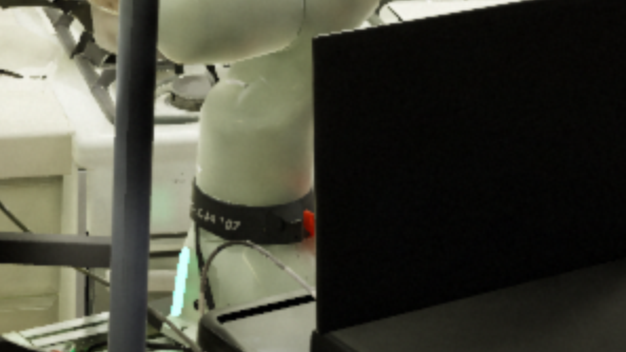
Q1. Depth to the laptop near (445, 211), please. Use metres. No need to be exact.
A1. 2.2

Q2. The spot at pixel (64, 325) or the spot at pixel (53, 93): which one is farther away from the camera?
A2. spot at pixel (53, 93)

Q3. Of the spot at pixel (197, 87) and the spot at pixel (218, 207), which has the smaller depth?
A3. spot at pixel (218, 207)

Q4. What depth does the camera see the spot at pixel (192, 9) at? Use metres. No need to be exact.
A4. 2.3

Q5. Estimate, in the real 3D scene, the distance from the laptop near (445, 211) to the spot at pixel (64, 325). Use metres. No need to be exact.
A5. 0.5

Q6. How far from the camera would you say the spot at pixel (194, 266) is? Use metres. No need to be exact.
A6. 2.5

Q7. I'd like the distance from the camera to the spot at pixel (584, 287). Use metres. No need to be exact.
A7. 2.2

